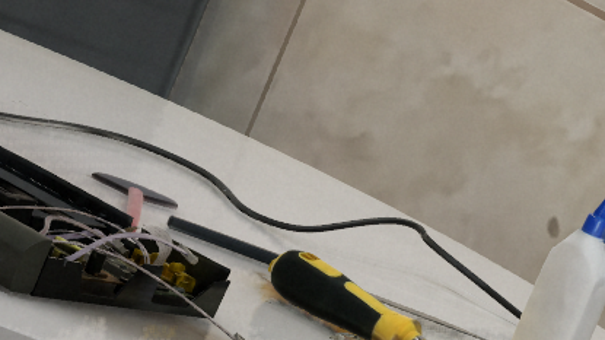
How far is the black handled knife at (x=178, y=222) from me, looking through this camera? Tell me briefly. Maybe 3.53 metres.
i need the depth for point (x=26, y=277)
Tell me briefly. Maybe 3.13 metres.
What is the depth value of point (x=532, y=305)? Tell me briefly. Estimated at 3.41 metres.
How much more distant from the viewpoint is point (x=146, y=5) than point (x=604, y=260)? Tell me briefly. Roughly 0.94 metres.
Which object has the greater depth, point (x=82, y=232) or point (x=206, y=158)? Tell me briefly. It would be point (x=206, y=158).
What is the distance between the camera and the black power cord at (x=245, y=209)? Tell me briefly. Approximately 3.69 metres.
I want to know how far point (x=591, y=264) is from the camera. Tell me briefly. 3.39 metres.
